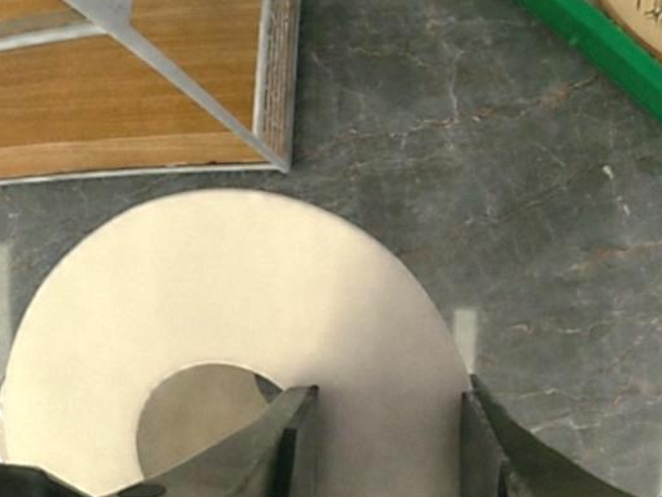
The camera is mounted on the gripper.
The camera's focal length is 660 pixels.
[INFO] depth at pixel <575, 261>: 36.9 centimetres.
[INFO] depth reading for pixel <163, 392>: 14.3 centimetres.
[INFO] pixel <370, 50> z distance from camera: 38.2 centimetres.
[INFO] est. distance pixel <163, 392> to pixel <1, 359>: 32.8 centimetres.
